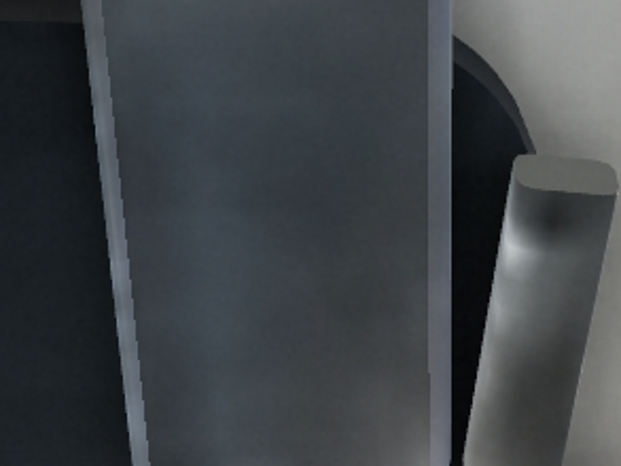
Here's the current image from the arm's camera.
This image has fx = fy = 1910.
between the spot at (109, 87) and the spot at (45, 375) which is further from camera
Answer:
spot at (45, 375)
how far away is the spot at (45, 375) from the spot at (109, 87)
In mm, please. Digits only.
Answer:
41
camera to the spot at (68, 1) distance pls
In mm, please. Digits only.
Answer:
167
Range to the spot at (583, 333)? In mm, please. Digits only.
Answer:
170
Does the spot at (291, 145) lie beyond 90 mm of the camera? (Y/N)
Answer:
Y
